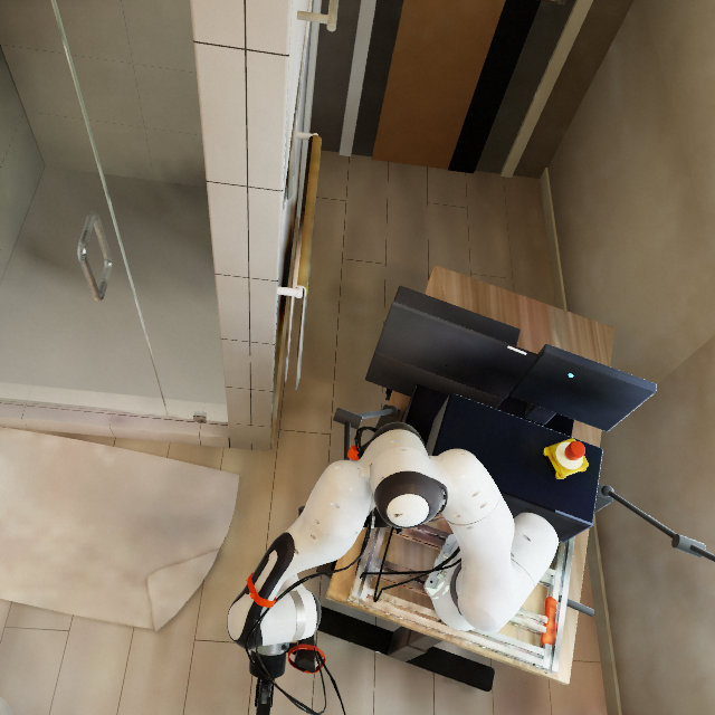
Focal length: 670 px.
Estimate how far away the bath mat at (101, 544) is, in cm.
223.8
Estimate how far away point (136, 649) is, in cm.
212.0
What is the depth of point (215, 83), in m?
1.087
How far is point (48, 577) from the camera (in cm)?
218.3
